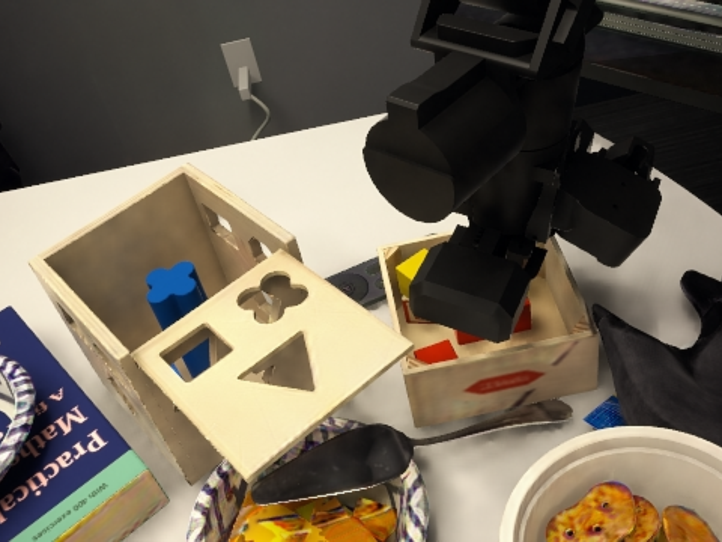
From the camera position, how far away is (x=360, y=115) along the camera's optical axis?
2115 mm

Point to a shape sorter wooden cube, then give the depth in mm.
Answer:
(100, 307), 636 mm

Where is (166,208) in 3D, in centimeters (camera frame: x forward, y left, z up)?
(63.6, 14.8, 4.7)

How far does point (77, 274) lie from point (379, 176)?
0.947 feet

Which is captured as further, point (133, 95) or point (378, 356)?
point (133, 95)

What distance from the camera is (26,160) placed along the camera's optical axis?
2.093 m

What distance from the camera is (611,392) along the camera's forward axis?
59.4 centimetres

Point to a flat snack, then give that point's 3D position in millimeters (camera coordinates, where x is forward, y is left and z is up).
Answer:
(620, 518), at (480, -146, -140)

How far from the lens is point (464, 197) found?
40.6 centimetres

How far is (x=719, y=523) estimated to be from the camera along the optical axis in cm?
48.7

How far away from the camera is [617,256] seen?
0.488m

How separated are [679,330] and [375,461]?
0.823ft

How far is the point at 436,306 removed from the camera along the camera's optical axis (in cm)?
47.7

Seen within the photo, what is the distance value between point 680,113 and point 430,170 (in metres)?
1.862

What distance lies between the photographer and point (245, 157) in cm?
88.4

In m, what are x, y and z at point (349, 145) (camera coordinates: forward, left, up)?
(0.865, 0.012, 0.129)

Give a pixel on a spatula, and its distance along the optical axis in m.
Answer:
(370, 444), 0.548 m

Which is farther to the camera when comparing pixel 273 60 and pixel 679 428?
pixel 273 60

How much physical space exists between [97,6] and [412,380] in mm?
1573
